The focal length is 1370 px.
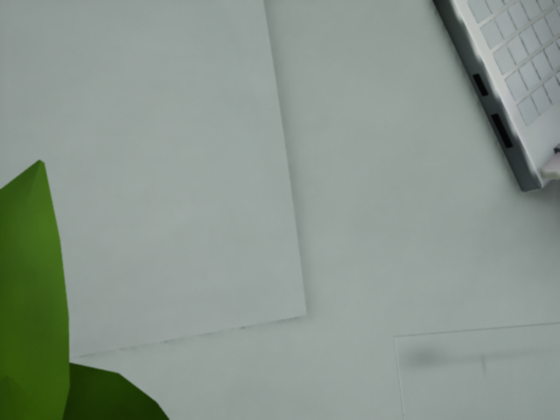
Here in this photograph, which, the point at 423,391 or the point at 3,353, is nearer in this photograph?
the point at 3,353

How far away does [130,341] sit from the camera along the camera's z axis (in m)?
0.644

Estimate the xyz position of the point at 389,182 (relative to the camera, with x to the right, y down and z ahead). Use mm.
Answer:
(64, -16, 799)

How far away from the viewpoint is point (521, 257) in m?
0.878

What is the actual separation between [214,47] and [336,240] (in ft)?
0.422

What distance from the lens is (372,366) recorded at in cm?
76.1

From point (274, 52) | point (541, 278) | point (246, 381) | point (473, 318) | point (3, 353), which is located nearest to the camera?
point (3, 353)

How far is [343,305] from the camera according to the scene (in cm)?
75.3

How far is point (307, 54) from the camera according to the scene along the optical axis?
2.520 ft

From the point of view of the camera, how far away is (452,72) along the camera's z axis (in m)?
0.861

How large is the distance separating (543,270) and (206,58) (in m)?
0.303

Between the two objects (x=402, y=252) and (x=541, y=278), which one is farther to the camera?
(x=541, y=278)

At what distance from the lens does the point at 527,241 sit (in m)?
0.885

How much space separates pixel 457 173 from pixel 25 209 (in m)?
0.589

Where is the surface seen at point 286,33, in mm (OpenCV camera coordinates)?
(4, -98, 759)

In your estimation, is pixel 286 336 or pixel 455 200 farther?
pixel 455 200

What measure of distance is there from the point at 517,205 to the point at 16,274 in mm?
644

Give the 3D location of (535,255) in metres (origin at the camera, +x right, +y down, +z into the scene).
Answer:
(0.166, 0.030, 0.889)

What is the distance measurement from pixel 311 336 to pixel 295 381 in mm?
28

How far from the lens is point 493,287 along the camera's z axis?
0.852 meters

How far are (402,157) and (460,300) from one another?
0.094 meters

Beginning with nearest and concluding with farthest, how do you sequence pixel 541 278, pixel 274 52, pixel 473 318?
pixel 274 52, pixel 473 318, pixel 541 278

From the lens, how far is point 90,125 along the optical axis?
2.130 feet
